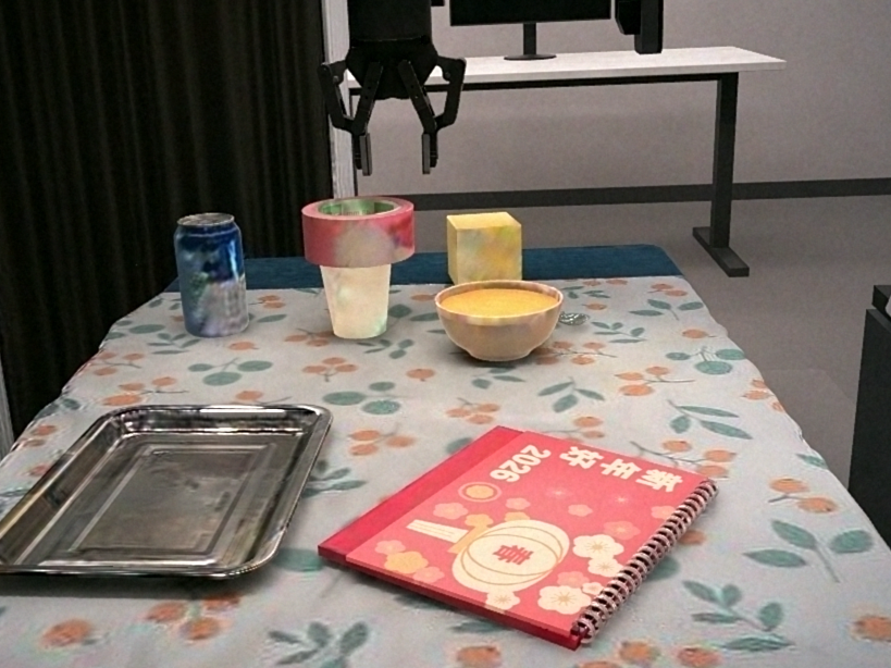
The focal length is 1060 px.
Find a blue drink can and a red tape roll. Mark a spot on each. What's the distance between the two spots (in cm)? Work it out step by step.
Blue drink can: pixel (201, 246), depth ≈ 103.3 cm
Red tape roll: pixel (339, 230), depth ≈ 97.2 cm
Offset in the image plane ≈ 13.8 cm
Depth offset = 103.3 − 97.2 = 6.1 cm
Straight-line distance = √(offset in the image plane² + depth offset²) = √(13.8² + 6.1²) = 15.1 cm
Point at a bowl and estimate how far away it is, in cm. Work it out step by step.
Pixel: (480, 333)
Edges: (440, 320), (558, 320)
Apparent span = 558 − 440 = 118 px
Real span ≈ 10.5 cm
Distance from the camera = focal length × real span ÷ apparent span = 1060 × 10.5 ÷ 118 = 94.3 cm
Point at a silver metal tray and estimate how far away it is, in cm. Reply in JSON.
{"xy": [237, 484], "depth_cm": 74.9}
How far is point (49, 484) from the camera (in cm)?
73.0
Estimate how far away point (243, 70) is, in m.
1.298
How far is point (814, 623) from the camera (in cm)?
56.3
